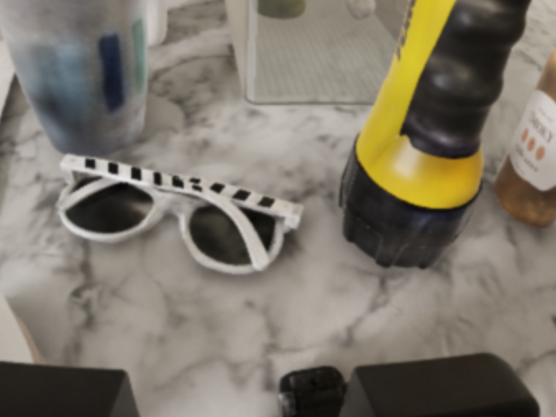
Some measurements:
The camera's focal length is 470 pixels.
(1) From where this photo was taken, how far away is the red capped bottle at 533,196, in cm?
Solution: About 23.8 cm from the camera.
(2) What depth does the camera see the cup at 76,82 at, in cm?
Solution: 21.0 cm.
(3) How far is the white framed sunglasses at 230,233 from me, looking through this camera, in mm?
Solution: Estimated at 224 mm.
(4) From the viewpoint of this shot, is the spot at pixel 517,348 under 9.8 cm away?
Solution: No
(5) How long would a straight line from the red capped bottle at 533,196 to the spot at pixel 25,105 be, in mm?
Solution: The distance is about 328 mm.
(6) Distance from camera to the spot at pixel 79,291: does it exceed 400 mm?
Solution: No
